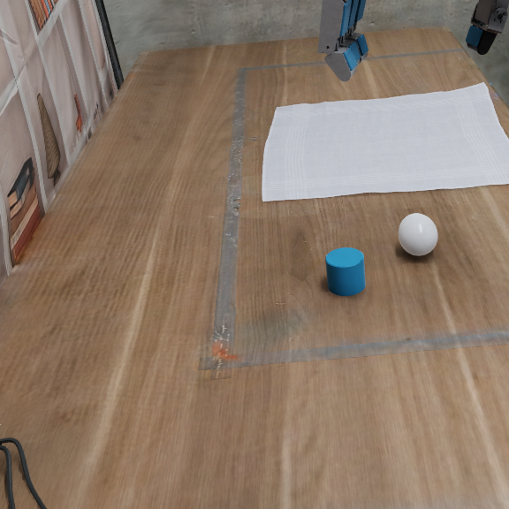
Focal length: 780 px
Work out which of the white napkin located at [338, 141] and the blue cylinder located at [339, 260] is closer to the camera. the blue cylinder
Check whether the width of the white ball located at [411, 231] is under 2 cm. nope
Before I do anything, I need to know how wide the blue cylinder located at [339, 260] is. approximately 4.2 cm
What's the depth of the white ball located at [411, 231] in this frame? approximately 91.0 cm
